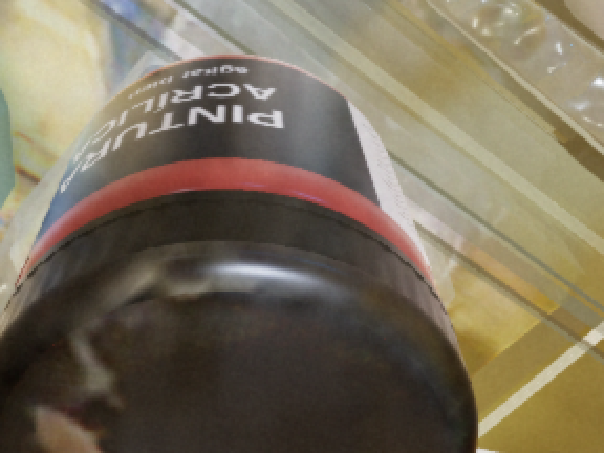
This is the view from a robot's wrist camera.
lens-to-point (116, 3) distance: 27.0 cm.
camera depth of point (483, 259): 36.4 cm.
point (66, 324) distance to camera: 8.7 cm.
depth to point (412, 361): 9.3 cm.
point (426, 451) depth (from camera): 10.2 cm.
Euclidean distance point (483, 259) to point (439, 430): 27.2 cm.
point (156, 235) camera depth: 8.9 cm.
point (426, 451) / point (156, 235) distance: 4.5 cm.
